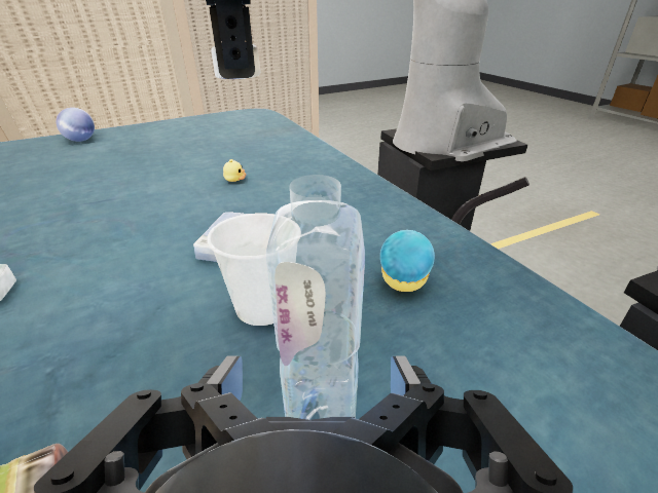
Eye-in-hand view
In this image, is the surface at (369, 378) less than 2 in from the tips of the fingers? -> no
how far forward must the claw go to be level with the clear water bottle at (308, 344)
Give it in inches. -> 0.3
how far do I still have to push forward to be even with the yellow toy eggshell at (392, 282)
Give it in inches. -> 6.8
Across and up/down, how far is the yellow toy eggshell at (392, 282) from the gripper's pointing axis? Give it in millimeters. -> right 67, up 20
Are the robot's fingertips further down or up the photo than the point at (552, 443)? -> up
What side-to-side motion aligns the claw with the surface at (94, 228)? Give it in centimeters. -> left 28.7
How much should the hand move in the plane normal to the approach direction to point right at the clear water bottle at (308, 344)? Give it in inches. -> left 0.2, up 0.5
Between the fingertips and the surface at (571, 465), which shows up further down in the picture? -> the surface at (571, 465)
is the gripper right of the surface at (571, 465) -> no
